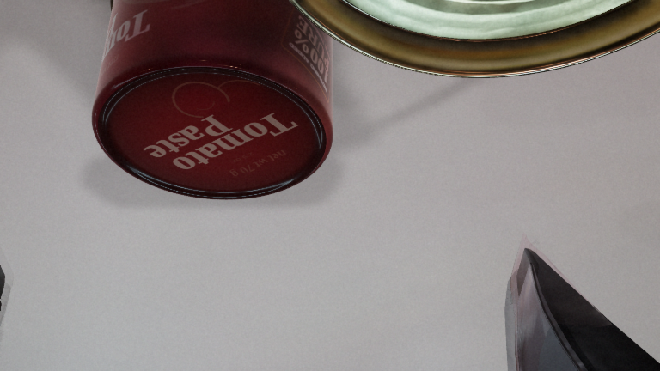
Prompt: Sighting down the gripper, is pixel (108, 50) within 2 centimetres of that line? Reply YES or NO.
Response: NO.

Prompt: Within 2.5 centimetres, is the end effector aimed at pixel (158, 184)? Reply YES or NO.
Response: NO.

Prompt: Where is pixel (130, 21) left-right relative to the gripper fingers, and how far? A rough figure will do. Write numbers in words.
Response: Three centimetres to the left.

Prompt: Pixel (130, 21): how far in front of the fingers, along the direction the hand points? A rough figure will do. Write numbers in words.
Response: Five centimetres.

